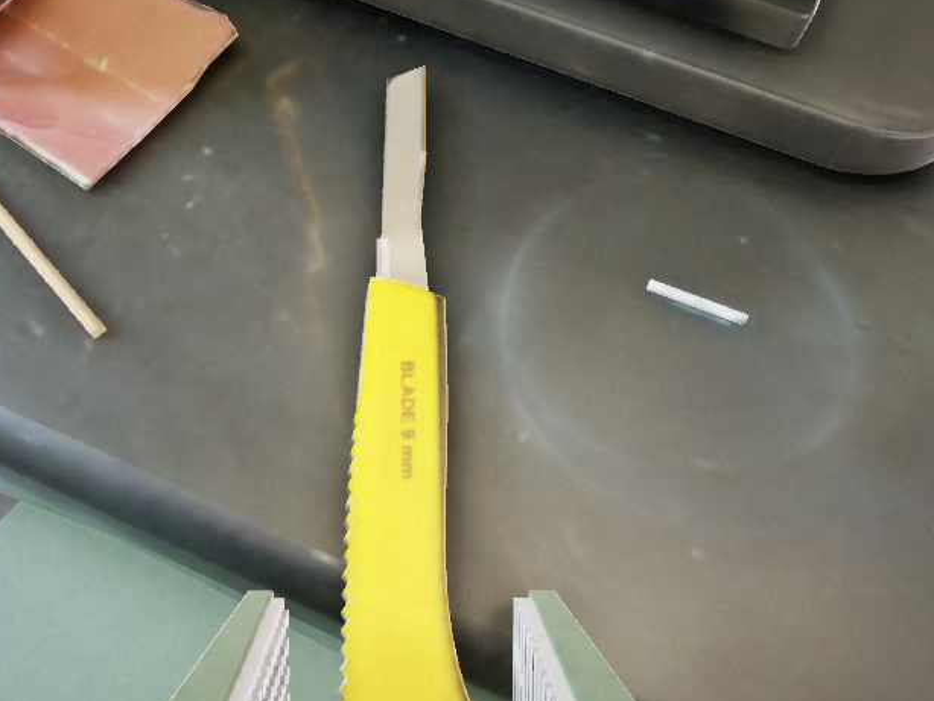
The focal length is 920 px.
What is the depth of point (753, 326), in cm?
21.8
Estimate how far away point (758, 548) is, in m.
0.20
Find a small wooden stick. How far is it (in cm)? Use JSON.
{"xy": [70, 297], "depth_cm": 21.7}
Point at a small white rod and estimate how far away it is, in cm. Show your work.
Location: (676, 294)
Endpoints: (648, 284), (746, 320)
Apparent span = √((746 - 648)² + (320 - 284)²) = 104 px
Real span ≈ 2.4 cm
Distance = focal length · real span / apparent span = 920 · 2.4 / 104 = 21.2 cm
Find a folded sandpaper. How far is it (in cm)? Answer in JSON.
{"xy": [108, 32], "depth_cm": 24.9}
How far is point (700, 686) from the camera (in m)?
0.18
